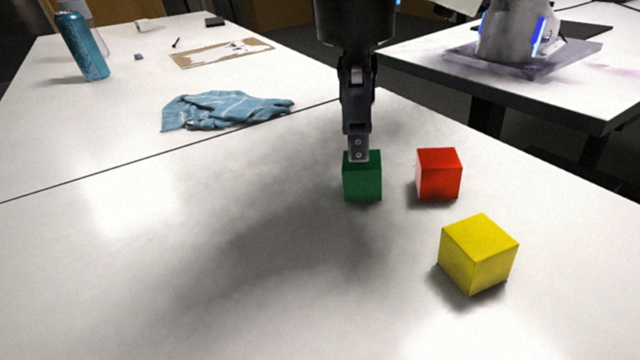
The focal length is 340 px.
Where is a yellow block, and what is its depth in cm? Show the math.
Position in the image: (465, 249)
Opposite edges: (453, 222), (502, 281)
Apparent size = sqrt((502 - 453)^2 + (281 - 222)^2) = 77 px
True size ≈ 7.3 cm
Distance from the camera = focal length * true size / apparent size = 340 * 7.3 / 77 = 32.2 cm
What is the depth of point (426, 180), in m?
0.413
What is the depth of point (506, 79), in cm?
71.1
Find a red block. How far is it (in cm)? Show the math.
Position in the image: (437, 183)
Opposite edges: (438, 147), (438, 199)
Apparent size = 199 - 147 = 52 px
True size ≈ 6.7 cm
Distance from the camera = focal length * true size / apparent size = 340 * 6.7 / 52 = 43.8 cm
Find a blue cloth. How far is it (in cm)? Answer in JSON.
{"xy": [238, 111], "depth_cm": 64.7}
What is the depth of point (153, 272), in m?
0.364
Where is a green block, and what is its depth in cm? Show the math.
Position in the image: (362, 179)
Opposite edges: (341, 175), (381, 175)
Apparent size = 381 - 341 = 40 px
True size ≈ 4.9 cm
Distance from the camera = focal length * true size / apparent size = 340 * 4.9 / 40 = 41.7 cm
